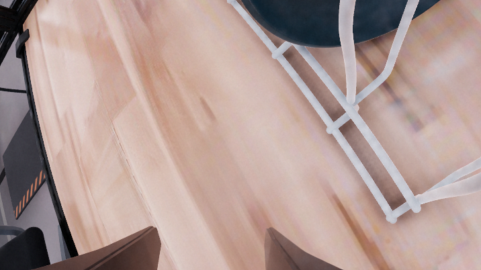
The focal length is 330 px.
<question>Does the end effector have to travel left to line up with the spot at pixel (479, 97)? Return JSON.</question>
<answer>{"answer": false}</answer>
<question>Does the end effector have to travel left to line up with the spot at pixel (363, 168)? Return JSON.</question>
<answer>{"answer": false}</answer>
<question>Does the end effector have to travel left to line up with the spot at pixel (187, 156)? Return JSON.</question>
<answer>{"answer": true}</answer>
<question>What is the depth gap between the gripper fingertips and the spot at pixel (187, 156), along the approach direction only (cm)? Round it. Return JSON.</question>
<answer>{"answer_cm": 14}</answer>
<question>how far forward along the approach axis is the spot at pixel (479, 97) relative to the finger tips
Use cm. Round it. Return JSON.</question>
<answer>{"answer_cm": 8}</answer>
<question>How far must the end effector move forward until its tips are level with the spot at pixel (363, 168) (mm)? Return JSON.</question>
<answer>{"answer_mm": 75}</answer>
